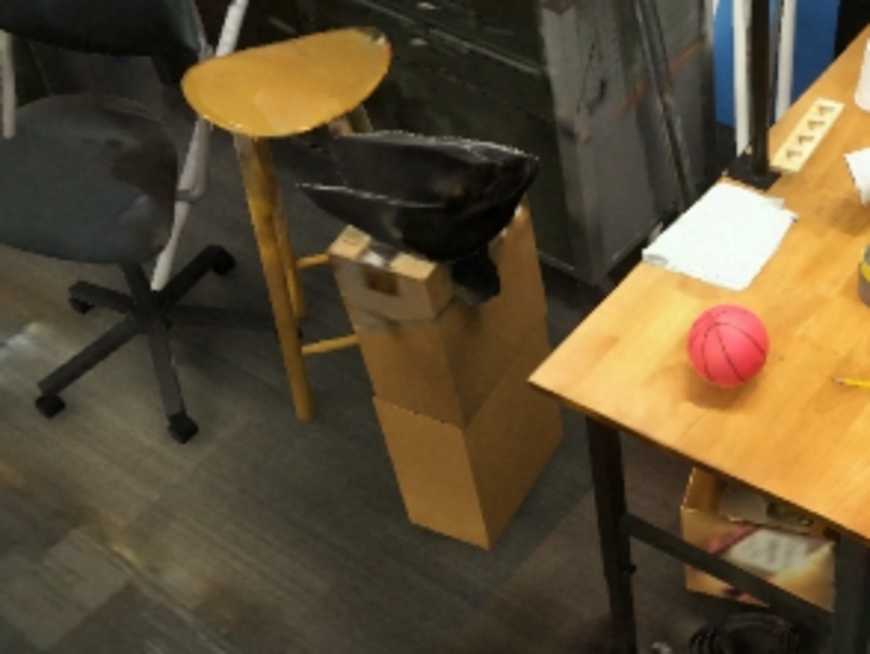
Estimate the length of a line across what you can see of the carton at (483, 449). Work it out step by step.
True span ≈ 39.1 cm
Opposite edges: (400, 488), (559, 415)
Apparent span = √((559 - 400)² + (488 - 415)²) = 175 px
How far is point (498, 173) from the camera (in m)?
2.358
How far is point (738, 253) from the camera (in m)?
2.226
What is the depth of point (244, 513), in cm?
308.0
